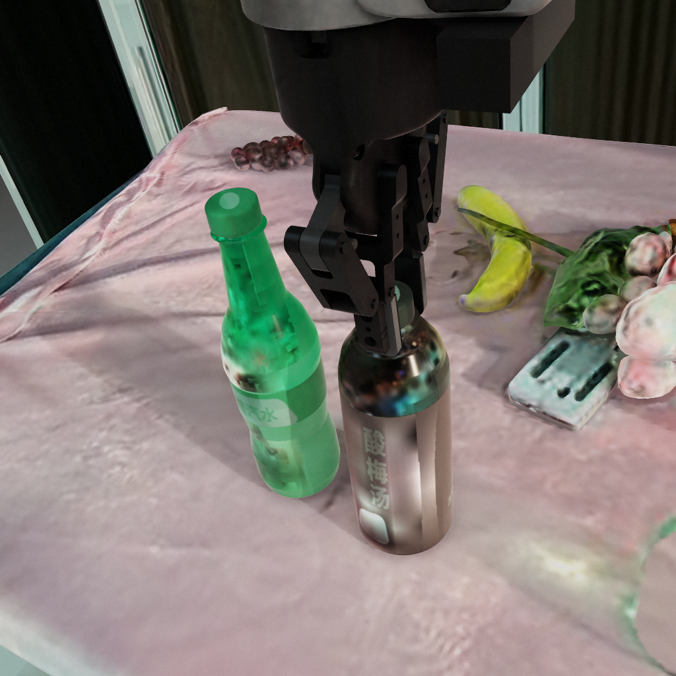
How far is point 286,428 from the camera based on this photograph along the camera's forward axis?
0.494 meters

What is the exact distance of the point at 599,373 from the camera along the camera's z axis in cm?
58.0

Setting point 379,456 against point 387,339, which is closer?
point 387,339

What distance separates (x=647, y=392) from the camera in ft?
1.773

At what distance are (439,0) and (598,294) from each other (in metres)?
0.391

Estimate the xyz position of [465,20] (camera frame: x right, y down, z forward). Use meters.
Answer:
(0.044, -0.108, 0.262)

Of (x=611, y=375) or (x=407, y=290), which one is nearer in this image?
(x=407, y=290)

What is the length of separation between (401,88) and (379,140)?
0.116ft

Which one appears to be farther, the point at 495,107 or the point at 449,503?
the point at 449,503

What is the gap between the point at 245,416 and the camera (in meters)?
0.501

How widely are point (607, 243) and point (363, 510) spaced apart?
320 millimetres

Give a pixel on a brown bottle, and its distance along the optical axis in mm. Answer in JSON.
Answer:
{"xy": [401, 471], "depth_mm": 441}

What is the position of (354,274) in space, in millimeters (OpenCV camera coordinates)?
(7, -27, 328)

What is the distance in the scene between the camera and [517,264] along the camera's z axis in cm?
66.4

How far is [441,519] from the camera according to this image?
19.13 inches

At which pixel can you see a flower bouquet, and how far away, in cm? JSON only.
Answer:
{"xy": [599, 280], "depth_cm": 61.1}

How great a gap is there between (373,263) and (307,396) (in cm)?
15.2

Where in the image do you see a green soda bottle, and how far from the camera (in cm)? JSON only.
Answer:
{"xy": [273, 392], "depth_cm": 47.2}

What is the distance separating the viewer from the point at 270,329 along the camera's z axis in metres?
0.452

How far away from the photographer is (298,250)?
12.43 inches
